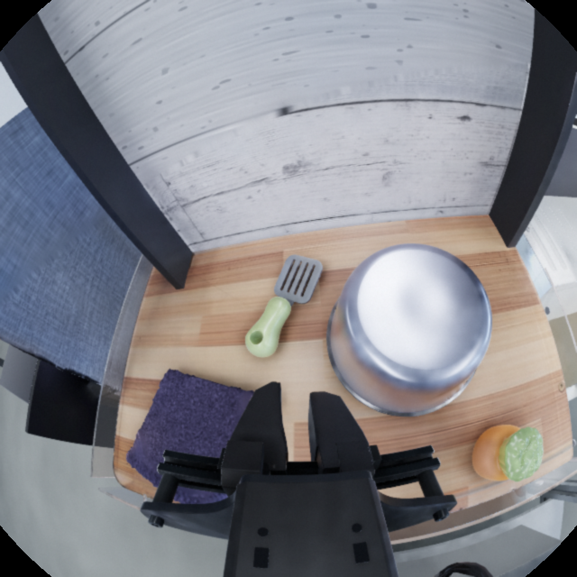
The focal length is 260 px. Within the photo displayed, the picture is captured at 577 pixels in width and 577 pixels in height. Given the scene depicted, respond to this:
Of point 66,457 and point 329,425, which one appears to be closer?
point 329,425

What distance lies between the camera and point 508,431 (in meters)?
0.097

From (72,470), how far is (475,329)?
1380 millimetres

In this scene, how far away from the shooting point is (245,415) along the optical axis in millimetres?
89

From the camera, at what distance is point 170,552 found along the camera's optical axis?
1.437ft

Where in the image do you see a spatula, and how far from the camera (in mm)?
[270, 325], 180 mm

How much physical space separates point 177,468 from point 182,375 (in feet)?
0.399

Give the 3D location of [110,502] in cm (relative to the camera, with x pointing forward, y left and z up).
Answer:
(54.4, 65.4, -78.7)

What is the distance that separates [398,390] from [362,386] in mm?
27

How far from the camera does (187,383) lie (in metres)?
0.176

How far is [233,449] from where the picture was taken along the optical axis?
0.070 m

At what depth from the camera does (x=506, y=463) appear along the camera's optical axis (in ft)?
0.253

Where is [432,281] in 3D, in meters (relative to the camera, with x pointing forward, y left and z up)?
(0.136, -0.085, 0.004)

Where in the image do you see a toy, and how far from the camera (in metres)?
(496, 443), 0.097 metres

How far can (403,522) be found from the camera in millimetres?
50

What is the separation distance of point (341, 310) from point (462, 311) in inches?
2.84

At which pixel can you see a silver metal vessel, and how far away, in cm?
[435, 305], 12.9 cm

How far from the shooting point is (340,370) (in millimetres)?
165

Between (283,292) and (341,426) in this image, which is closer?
(341,426)

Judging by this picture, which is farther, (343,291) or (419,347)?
(343,291)
